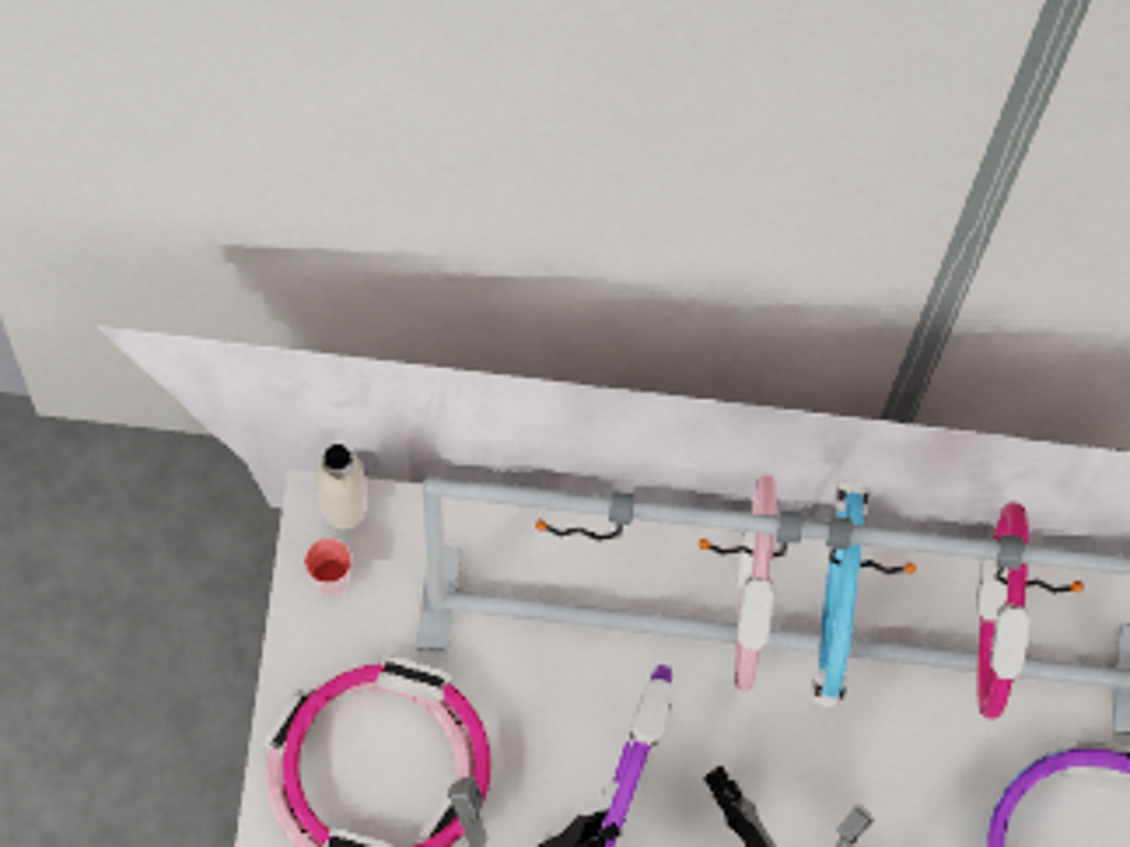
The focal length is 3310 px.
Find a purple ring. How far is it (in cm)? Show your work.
Pixel: (634, 750)
Endpoints: (606, 825), (671, 666)
Apparent size = sqrt((671 - 606)^2 + (825 - 666)^2) = 172 px
Real size ≈ 22.8 cm
Distance from the camera = focal length * real size / apparent size = 3310 * 22.8 / 172 = 438.8 cm
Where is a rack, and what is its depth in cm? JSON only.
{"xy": [439, 621], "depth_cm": 454.4}
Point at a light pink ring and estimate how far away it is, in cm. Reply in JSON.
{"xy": [299, 698], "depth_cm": 449.8}
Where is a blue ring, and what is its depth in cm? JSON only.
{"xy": [837, 628], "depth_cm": 412.3}
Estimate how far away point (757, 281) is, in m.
4.490
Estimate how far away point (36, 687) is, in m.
5.327
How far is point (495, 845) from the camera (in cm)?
445.2
